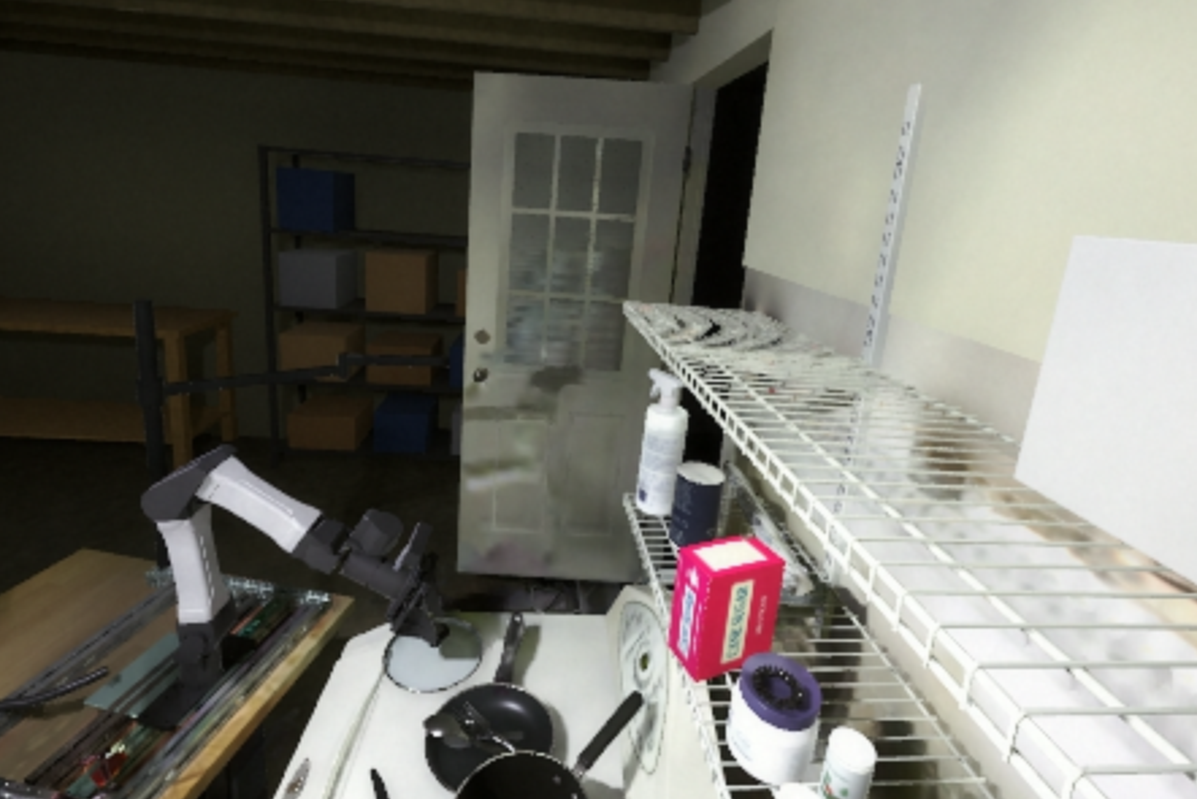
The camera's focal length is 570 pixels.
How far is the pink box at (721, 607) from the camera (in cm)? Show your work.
Actual size ≈ 13.9 cm
Edges: (672, 601), (776, 614)
Apparent size = sqrt((776 - 672)^2 + (614 - 601)^2) = 105 px
Distance = focal length * actual size / apparent size = 570 * 13.9 / 105 = 75.5 cm
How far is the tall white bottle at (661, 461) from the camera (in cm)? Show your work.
Actual size ≈ 20.9 cm
Edges: (655, 514), (668, 409)
Apparent size = sqrt((668 - 655)^2 + (514 - 409)^2) = 106 px
Distance = focal length * actual size / apparent size = 570 * 20.9 / 106 = 112.4 cm
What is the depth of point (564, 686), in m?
1.074
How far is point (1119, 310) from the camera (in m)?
0.396
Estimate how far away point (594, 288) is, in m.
2.211
